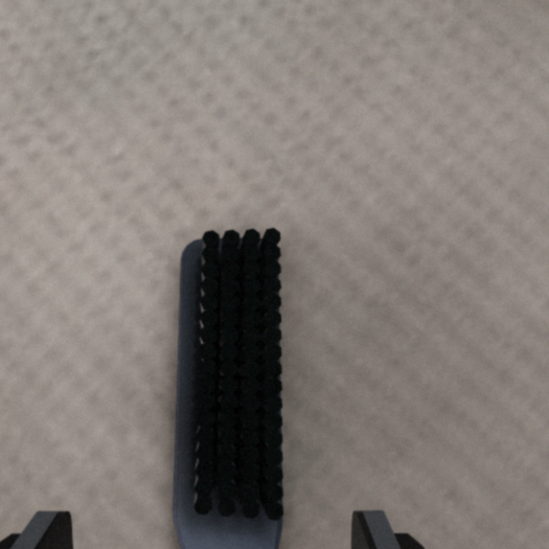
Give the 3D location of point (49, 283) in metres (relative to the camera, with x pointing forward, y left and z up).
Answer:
(0.205, 0.085, -0.004)

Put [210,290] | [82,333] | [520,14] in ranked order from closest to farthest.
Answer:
[210,290]
[82,333]
[520,14]

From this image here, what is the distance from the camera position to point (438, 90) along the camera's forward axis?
0.223 meters

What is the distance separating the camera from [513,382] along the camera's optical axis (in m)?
0.205

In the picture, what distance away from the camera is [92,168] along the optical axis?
0.698 feet

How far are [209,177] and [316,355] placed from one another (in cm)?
7.9

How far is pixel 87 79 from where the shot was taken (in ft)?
0.717

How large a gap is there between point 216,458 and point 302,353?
0.160ft

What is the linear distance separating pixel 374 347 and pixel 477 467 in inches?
2.21

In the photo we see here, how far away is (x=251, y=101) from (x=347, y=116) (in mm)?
38

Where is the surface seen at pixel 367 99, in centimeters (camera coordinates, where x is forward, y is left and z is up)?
(22.1, -3.6, 6.9)

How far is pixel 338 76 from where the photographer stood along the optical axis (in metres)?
0.223

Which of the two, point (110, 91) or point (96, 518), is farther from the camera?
point (110, 91)

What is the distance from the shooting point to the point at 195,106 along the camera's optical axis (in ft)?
0.716

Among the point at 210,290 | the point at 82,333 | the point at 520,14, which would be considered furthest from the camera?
the point at 520,14

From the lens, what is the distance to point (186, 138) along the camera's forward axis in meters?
0.216

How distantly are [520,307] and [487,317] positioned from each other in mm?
13

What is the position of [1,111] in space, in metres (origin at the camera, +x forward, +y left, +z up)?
(0.215, 0.108, 0.064)

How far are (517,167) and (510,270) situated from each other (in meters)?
0.041

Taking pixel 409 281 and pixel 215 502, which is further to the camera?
pixel 409 281

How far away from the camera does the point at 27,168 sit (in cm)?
21.2

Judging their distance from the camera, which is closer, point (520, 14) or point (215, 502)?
point (215, 502)

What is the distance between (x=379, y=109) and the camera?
8.70 inches
